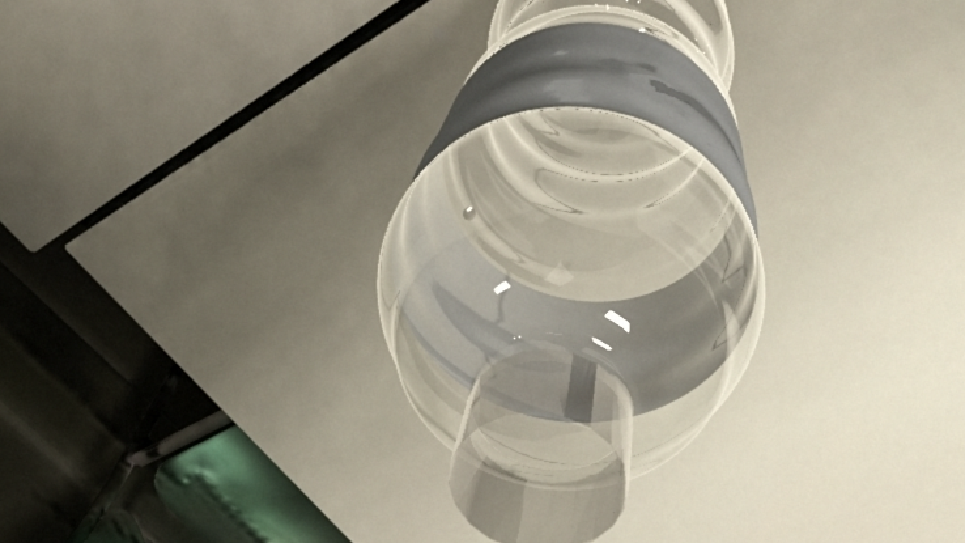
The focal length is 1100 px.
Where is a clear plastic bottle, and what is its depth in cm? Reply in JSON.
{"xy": [548, 329], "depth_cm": 17.4}
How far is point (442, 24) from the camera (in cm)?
37.1
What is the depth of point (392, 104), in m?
0.385
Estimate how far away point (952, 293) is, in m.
0.411
